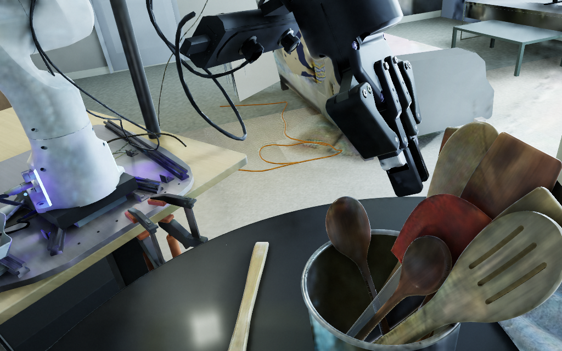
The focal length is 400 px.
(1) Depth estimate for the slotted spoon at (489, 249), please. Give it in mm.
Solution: 281 mm
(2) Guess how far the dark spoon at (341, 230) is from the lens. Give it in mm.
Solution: 398 mm
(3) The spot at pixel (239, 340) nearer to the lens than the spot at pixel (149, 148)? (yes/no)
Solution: yes
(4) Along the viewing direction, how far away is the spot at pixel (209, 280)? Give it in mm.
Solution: 605 mm
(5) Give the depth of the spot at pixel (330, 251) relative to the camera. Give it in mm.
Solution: 411 mm
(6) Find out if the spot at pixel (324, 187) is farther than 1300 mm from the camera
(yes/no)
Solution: yes
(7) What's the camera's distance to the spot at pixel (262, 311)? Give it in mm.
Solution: 542 mm
